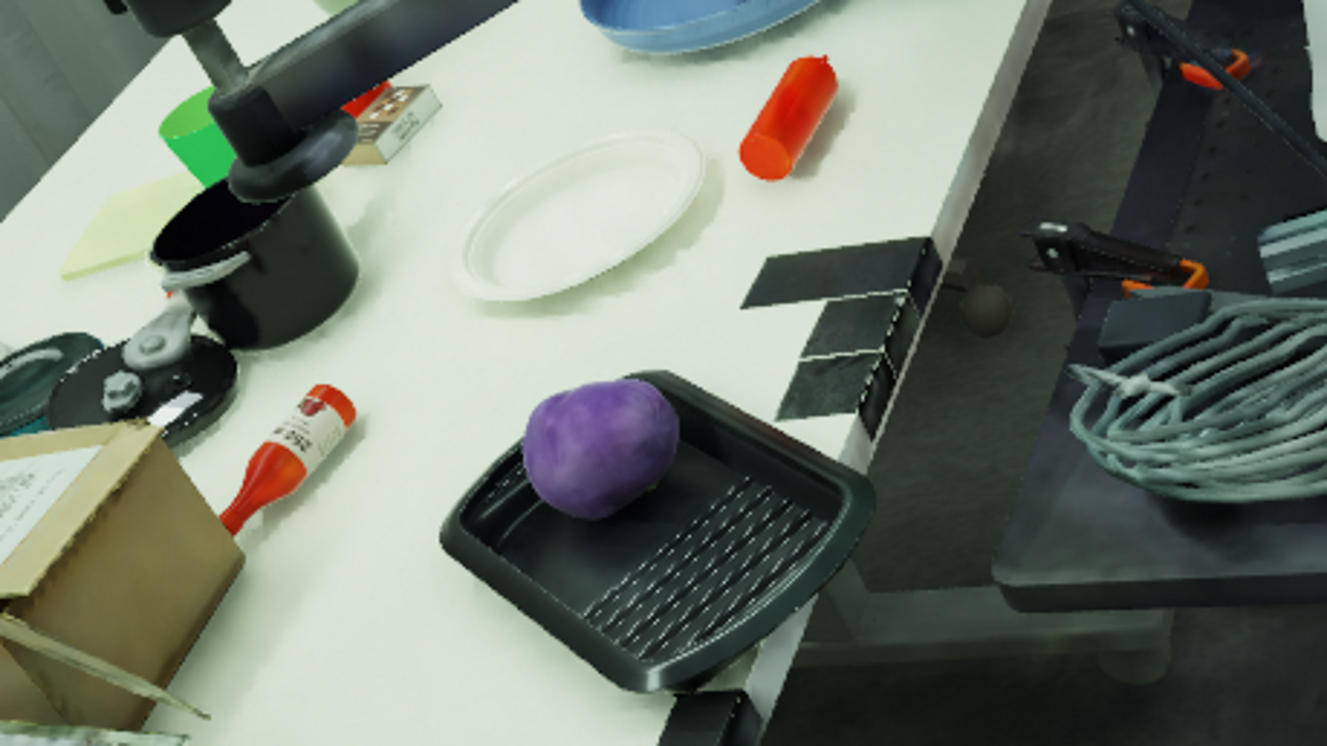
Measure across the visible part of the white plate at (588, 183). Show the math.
True span ≈ 17.7 cm
Edges: (451, 278), (702, 152)
Span in pixels = √((702 - 451)² + (278 - 152)²) = 281 px
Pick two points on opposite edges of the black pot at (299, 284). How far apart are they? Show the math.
True span ≈ 11.2 cm
Edges: (201, 317), (323, 195)
Span in pixels = √((323 - 201)² + (317 - 195)²) = 173 px
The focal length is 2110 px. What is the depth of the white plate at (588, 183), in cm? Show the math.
Depth = focal length × true span / span in pixels = 2110 × 17.7 / 281 = 132.9 cm
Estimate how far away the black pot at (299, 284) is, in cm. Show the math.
Depth = focal length × true span / span in pixels = 2110 × 11.2 / 173 = 136.6 cm
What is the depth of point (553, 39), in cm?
161.7
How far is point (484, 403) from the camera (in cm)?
123.5
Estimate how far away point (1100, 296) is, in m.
1.163
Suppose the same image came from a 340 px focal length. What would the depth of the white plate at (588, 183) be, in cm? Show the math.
Depth = focal length × true span / span in pixels = 340 × 17.7 / 281 = 21.4 cm
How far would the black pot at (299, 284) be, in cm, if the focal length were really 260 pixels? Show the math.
Depth = focal length × true span / span in pixels = 260 × 11.2 / 173 = 16.8 cm
